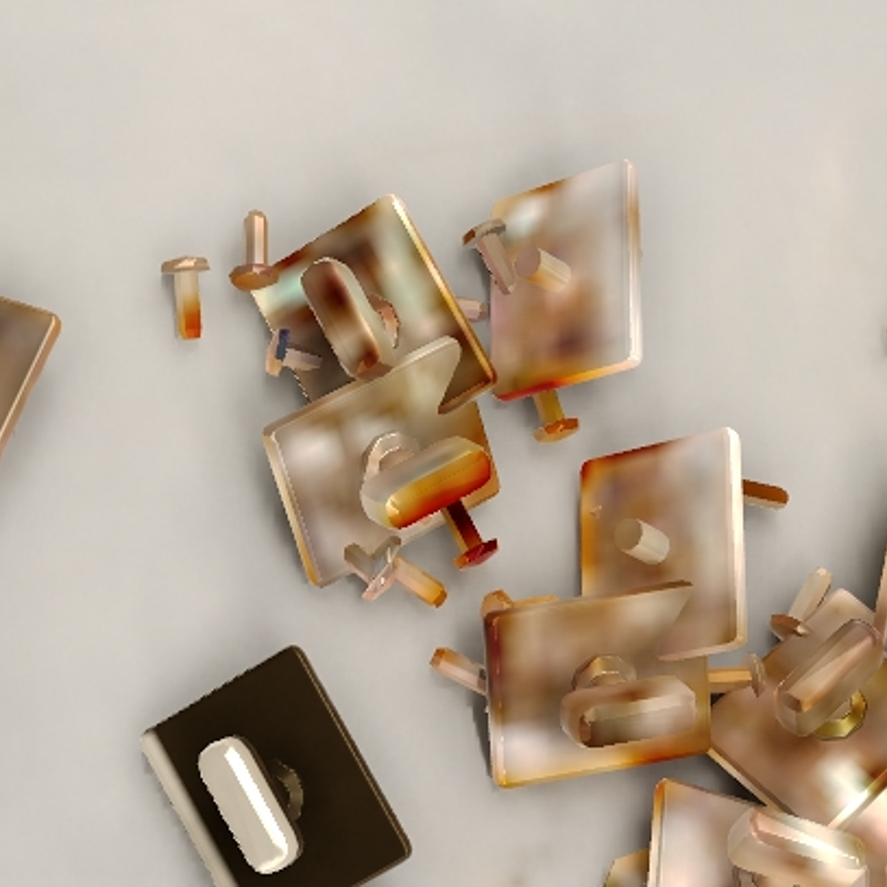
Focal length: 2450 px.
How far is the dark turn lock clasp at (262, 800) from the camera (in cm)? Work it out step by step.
Physical span ≈ 2.0 cm
Endpoints: (191, 840), (358, 747)
Span in pixels = √((358 − 191)² + (840 − 747)²) = 191 px
Depth = focal length × physical span ÷ span in pixels = 2450 × 2.0 ÷ 191 = 25.7 cm
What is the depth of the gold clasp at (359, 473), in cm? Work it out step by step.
Physical span ≈ 2.5 cm
Endpoints: (285, 510), (479, 414)
Span in pixels = √((479 − 285)² + (510 − 414)²) = 216 px
Depth = focal length × physical span ÷ span in pixels = 2450 × 2.5 ÷ 216 = 28.4 cm
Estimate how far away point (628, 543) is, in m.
0.265
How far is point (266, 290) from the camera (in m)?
0.276
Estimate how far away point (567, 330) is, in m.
0.275
